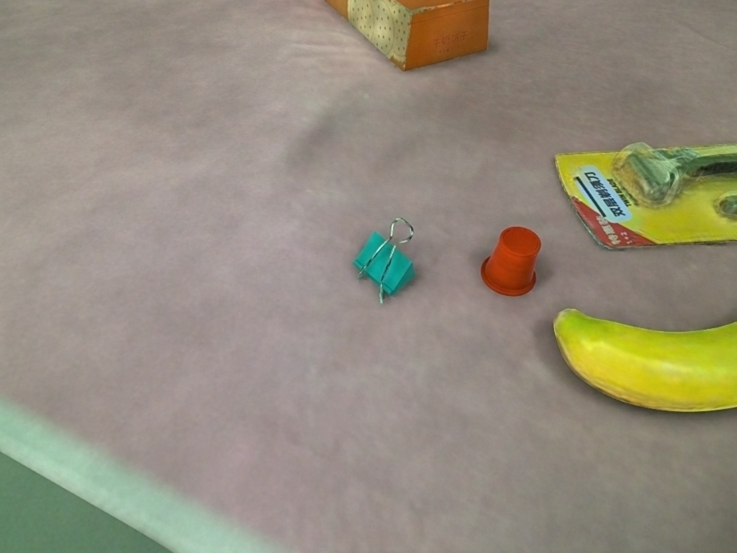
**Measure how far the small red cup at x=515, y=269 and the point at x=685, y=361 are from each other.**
0.085 metres

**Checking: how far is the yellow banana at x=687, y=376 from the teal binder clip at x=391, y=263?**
0.145 metres

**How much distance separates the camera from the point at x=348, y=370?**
0.232 metres

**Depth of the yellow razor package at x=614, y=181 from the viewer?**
0.324 metres

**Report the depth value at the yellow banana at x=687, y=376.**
0.199 metres

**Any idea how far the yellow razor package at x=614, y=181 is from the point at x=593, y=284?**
0.098 metres

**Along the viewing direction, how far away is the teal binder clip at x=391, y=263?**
0.262 metres

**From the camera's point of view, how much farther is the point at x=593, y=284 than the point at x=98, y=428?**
0.056 metres

